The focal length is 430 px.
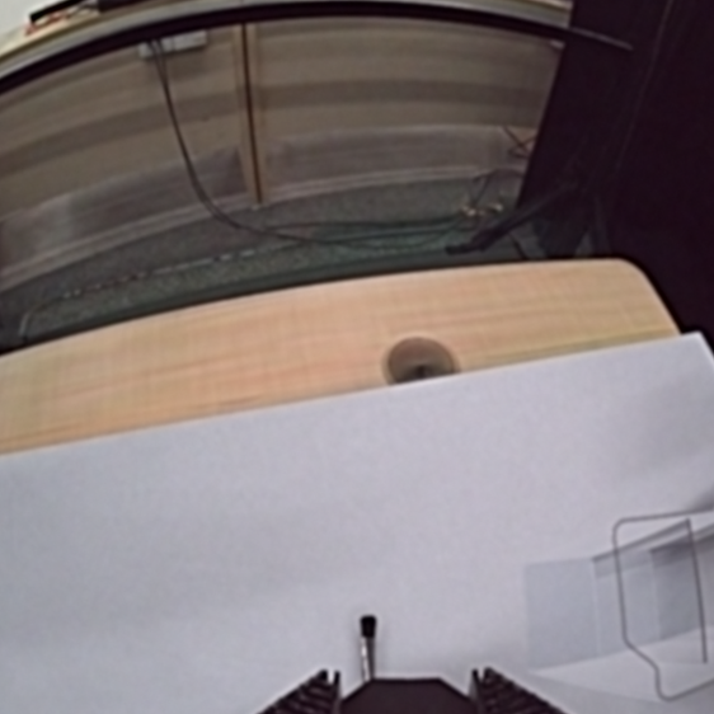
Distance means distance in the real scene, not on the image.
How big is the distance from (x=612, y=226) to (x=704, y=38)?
0.749m

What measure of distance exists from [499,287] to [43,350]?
36.3 centimetres

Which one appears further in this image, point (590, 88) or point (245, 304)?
point (590, 88)

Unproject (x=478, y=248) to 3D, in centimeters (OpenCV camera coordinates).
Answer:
(35.1, -32.4, 121.1)

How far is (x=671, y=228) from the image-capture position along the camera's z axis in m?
1.033

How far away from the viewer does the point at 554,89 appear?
0.797m

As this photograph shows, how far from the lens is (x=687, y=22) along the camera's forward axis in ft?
1.806

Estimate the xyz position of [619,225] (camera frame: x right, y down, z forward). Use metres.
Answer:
(0.886, -0.474, 1.251)

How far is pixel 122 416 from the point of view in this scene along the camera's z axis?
25.2cm

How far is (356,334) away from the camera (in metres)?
0.293

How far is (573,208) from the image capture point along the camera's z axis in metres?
1.080

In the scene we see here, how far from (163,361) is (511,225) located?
1.122m

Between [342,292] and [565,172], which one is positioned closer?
[342,292]

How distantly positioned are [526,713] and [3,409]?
1.174 feet

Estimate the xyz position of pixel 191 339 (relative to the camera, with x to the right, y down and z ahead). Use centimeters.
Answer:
(-11.5, -1.3, 28.7)

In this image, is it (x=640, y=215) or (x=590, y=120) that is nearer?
(x=590, y=120)

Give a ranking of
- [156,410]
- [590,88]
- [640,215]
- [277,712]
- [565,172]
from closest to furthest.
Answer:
[277,712] < [156,410] < [590,88] < [565,172] < [640,215]

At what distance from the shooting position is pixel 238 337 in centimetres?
28.9

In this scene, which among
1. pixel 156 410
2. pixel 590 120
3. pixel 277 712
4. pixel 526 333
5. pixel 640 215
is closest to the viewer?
pixel 277 712

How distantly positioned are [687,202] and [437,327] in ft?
3.900

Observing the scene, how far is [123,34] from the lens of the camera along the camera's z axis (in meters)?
0.520

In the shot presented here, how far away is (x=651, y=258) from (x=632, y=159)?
32.9cm

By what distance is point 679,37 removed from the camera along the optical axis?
0.592 m
